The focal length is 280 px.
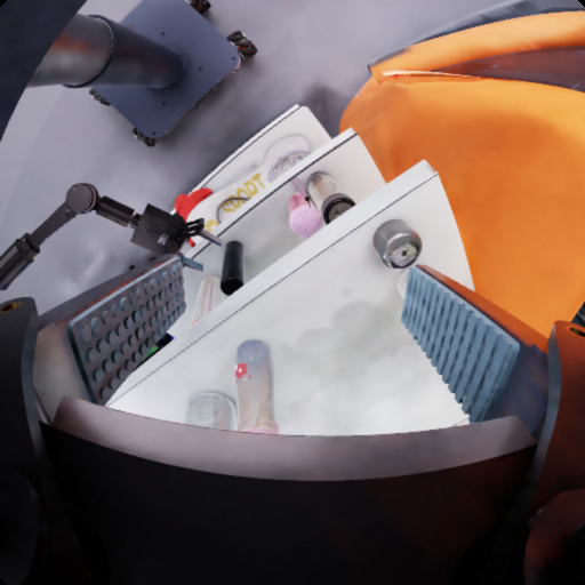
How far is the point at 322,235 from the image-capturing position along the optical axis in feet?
1.28

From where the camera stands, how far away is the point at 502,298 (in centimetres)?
41.4

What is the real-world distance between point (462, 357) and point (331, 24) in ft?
4.80

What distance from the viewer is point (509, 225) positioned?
1.234ft

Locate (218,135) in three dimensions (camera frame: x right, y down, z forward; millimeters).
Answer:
(-346, -737, 1150)

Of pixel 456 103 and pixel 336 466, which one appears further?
pixel 456 103

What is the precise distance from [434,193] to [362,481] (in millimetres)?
412

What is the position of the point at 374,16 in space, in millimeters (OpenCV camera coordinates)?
(381, -1286, 822)

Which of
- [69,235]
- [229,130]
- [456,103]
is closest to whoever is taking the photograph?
[456,103]

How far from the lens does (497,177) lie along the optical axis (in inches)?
14.62

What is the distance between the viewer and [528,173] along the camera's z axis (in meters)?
0.30

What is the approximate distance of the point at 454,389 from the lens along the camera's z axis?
0.06m

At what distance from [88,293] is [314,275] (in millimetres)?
368

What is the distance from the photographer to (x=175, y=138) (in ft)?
3.68

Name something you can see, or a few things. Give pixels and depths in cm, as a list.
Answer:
- clear bottle (321,184): 60.1 cm
- black thermos (237,250): 73.2 cm
- pink container (302,218): 61.5 cm

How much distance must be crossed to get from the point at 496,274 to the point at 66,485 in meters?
0.57

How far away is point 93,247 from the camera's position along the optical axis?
4.550 ft

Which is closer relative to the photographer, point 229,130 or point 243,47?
point 243,47
